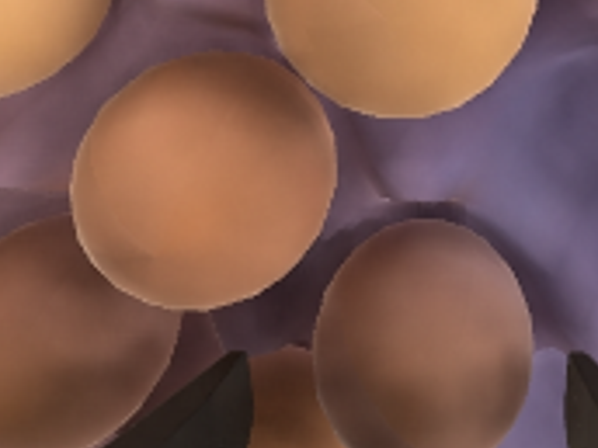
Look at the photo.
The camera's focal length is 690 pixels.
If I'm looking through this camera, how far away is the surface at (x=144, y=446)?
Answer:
approximately 94 mm
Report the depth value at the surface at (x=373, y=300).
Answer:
approximately 120 mm
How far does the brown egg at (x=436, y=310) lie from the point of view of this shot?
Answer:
approximately 115 mm
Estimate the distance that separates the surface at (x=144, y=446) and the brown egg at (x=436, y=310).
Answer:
approximately 47 mm
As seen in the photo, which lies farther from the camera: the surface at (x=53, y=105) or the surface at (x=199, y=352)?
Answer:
the surface at (x=199, y=352)
